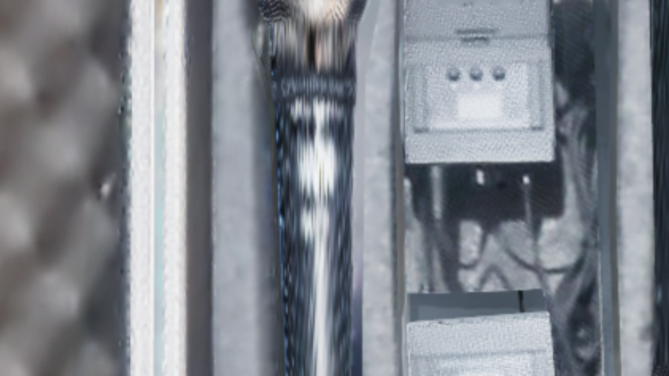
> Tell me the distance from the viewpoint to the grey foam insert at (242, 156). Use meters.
0.49 metres
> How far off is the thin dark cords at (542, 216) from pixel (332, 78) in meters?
0.10 metres
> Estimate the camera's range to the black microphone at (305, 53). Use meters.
0.49 metres
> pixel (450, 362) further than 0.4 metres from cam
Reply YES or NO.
YES
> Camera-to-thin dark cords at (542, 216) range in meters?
0.50 metres
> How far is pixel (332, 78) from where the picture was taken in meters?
0.49 metres
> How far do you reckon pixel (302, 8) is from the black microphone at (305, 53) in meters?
0.02 metres
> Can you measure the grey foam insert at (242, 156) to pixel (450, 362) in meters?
0.12 metres
